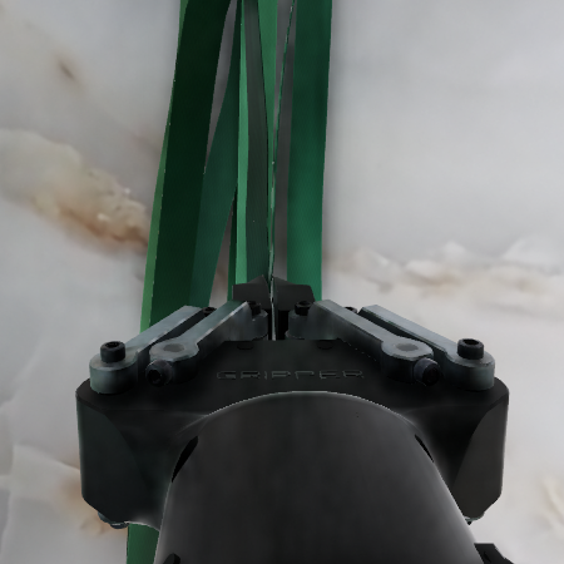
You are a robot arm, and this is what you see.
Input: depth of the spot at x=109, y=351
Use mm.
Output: Around 118 mm.
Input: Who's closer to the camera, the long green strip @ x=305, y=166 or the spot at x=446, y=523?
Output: The spot at x=446, y=523 is nearer the lens.
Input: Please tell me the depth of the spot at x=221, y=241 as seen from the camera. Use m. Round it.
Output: Somewhere near 0.26 m.
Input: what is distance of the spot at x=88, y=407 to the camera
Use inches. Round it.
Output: Depth: 5 in.
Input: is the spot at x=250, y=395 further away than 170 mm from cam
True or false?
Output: False.
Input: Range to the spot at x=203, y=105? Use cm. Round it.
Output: Roughly 22 cm.
